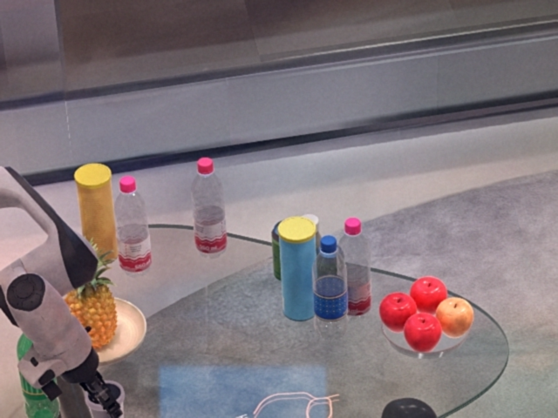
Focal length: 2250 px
(1) Which object lies further away from the lens, the spot at [464, 212] or the water bottle at [125, 223]?
Solution: Looks like the spot at [464, 212].
(2) What distance separates the water bottle at [125, 223] from the yellow-orange apple at [459, 319]? In m, please.
Solution: 0.67 m
(3) Identify the one closer to the camera: the yellow-orange apple at [459, 319] or the spot at [453, 228].
Solution: the yellow-orange apple at [459, 319]
(4) How far away from the viewer does the spot at [50, 248] sit? In m, please.
Solution: Depth: 3.82 m.
(5) Camera-to-spot at [41, 273] range? In m, please.
Solution: 3.80 m from the camera.
